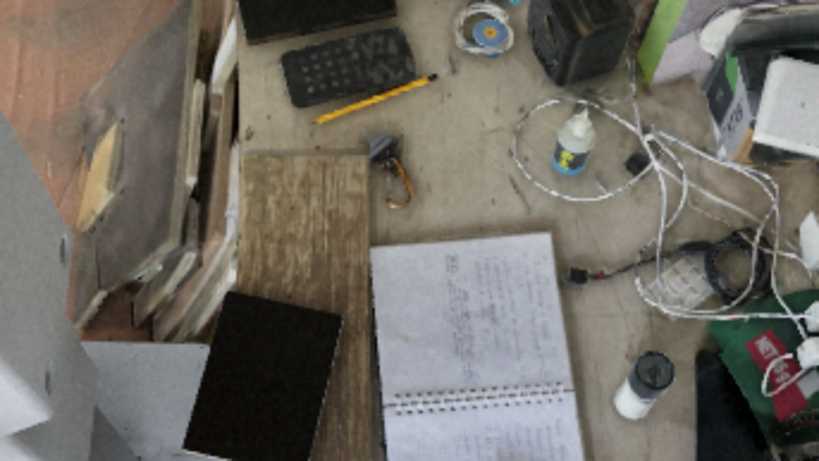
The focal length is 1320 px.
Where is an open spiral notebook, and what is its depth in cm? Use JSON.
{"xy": [471, 412], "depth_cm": 151.1}
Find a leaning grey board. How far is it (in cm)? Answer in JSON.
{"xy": [163, 177], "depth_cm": 216.4}
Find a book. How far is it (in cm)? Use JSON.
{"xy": [667, 46], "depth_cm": 160.4}
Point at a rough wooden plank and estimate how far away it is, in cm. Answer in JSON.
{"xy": [318, 211], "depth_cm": 161.0}
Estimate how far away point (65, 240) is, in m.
1.246
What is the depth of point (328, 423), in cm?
150.2
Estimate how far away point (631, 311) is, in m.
1.570
